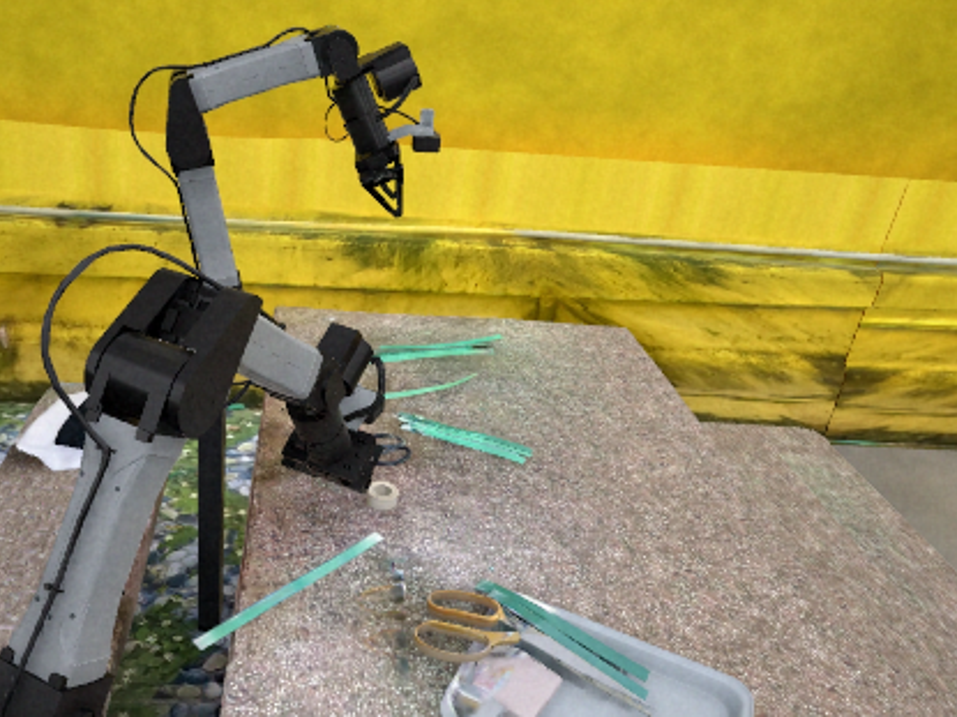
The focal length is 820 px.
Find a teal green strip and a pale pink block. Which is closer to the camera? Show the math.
Teal green strip: pixel (321, 570), depth: about 97.1 cm
Pale pink block: pixel (510, 688), depth: about 82.7 cm
Depths: 82.7 < 97.1
Closer to the camera: pale pink block
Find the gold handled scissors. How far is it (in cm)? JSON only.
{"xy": [570, 655], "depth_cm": 85.7}
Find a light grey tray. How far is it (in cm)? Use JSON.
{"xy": [699, 683], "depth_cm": 86.6}
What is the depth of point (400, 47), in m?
1.183
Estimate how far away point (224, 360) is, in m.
0.633
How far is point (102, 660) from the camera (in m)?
0.623
